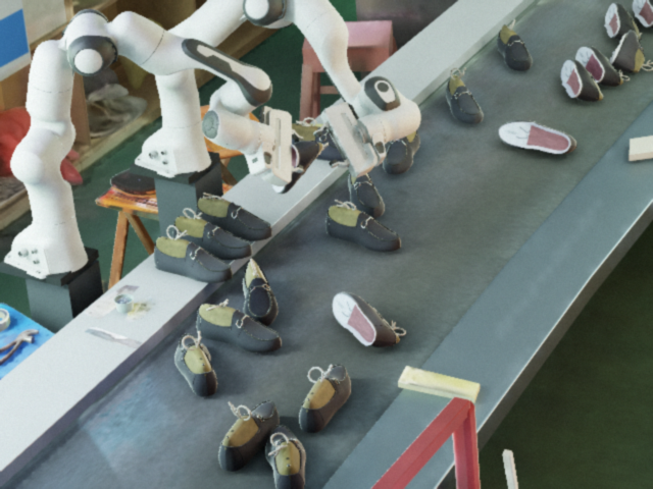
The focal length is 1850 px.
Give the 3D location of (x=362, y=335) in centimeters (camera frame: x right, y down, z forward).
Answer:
(8.8, 22.2, 451.9)

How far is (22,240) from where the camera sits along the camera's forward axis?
4846mm

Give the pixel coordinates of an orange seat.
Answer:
[132,205]

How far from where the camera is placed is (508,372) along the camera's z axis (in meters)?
4.343

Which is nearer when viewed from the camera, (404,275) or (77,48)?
(77,48)

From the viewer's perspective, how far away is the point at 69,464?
13.689 ft

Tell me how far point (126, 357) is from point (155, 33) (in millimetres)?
797

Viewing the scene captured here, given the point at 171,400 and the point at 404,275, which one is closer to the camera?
the point at 171,400

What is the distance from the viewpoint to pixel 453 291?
186.39 inches

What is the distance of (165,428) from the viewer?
4.274 m

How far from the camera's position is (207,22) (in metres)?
5.093

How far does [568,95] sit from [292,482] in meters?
2.170

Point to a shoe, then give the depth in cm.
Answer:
(467,104), 560.6 cm

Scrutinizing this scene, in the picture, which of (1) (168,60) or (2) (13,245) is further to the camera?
(2) (13,245)

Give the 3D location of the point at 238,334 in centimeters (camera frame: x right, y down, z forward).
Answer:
(-21.6, 22.1, 453.6)

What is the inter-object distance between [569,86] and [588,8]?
70.1 centimetres

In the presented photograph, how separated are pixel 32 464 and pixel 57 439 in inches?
4.04

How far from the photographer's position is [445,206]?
514.4 cm

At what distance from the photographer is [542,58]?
599.3 centimetres
